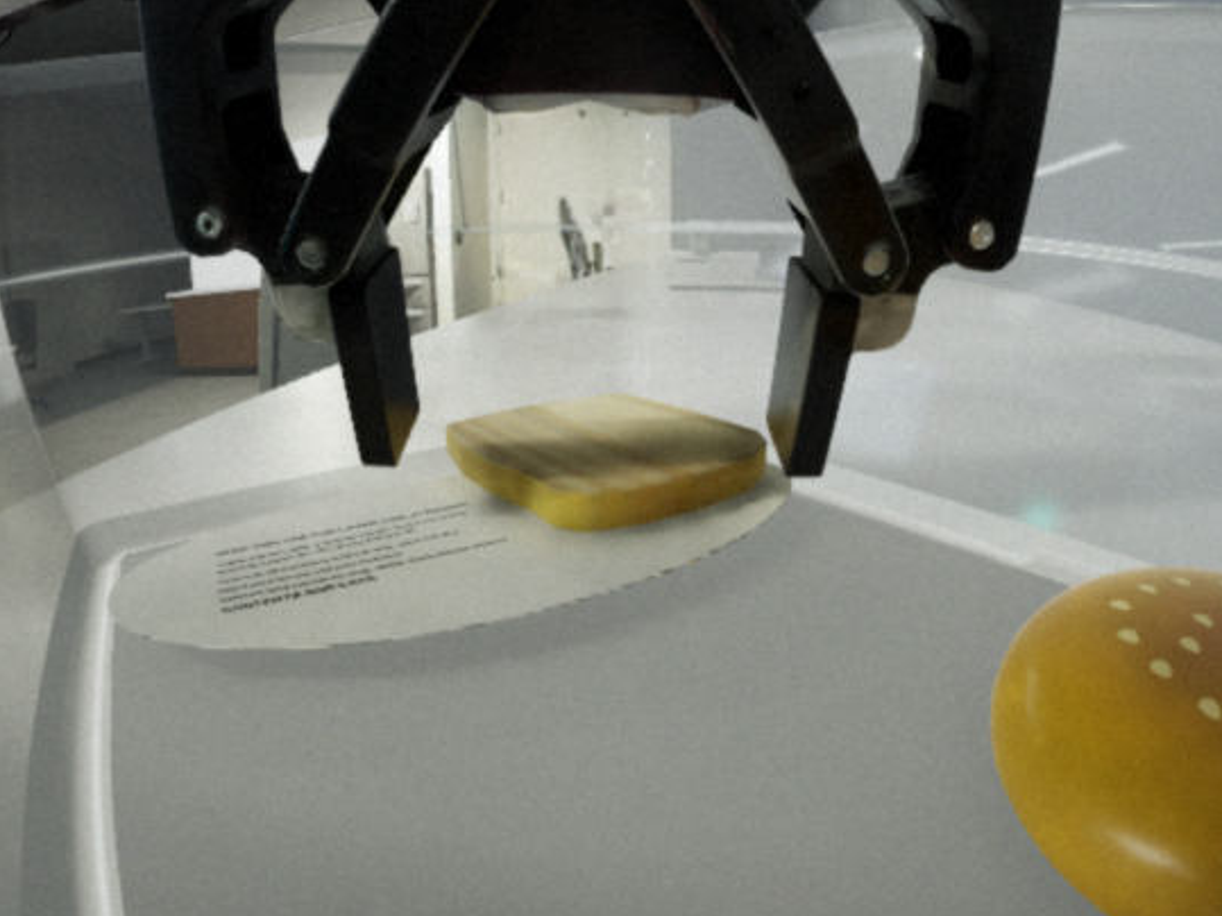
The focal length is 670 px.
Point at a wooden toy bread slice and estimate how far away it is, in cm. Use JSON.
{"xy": [640, 445], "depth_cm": 14.6}
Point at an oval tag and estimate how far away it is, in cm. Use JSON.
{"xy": [268, 599], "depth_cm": 9.8}
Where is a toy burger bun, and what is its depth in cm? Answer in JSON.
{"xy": [1186, 799], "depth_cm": 3.6}
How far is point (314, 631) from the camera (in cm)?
9.0
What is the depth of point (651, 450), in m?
0.14
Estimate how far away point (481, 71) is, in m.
0.08
